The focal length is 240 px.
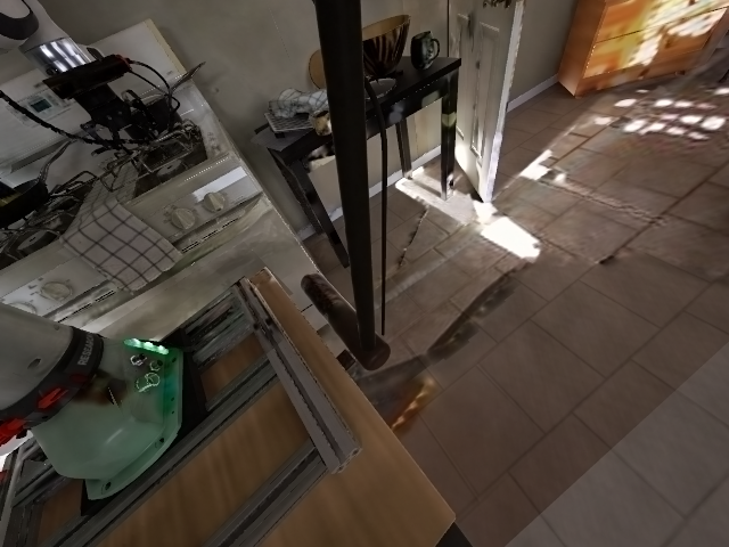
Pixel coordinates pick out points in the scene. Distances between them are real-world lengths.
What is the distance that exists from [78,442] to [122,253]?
466mm

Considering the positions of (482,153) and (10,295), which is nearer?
(10,295)

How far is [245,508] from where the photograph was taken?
293 mm

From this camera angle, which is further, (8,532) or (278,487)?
(8,532)

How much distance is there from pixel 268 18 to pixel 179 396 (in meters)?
1.458

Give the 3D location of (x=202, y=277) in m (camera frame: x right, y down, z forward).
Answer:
(-0.512, 0.013, 0.761)

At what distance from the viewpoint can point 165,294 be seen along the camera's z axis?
735 millimetres

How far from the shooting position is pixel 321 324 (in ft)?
4.023

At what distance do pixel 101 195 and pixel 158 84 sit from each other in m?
0.440

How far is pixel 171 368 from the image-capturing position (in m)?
0.421

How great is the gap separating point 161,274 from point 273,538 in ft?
2.084

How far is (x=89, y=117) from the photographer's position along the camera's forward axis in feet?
2.627

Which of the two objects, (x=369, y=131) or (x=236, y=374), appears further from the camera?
(x=369, y=131)

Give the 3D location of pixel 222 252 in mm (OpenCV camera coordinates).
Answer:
(-439, -65, 746)

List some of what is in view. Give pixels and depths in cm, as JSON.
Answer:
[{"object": "grate", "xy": [155, 143], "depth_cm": 64.2}, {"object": "frying pan", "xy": [15, 209], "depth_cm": 65.6}]

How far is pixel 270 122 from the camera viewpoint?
3.395ft

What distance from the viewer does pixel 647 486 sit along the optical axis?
70.1 centimetres

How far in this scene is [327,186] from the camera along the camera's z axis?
1.653 m
